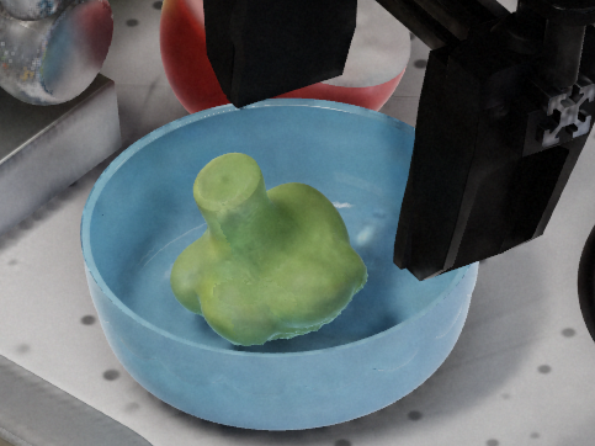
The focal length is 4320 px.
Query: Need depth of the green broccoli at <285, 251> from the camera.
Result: 0.812 m.
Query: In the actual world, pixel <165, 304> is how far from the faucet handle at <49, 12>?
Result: 0.061 m.
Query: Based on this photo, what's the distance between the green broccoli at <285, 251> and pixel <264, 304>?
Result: 0.011 m.
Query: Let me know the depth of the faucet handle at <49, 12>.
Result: 0.830 m.
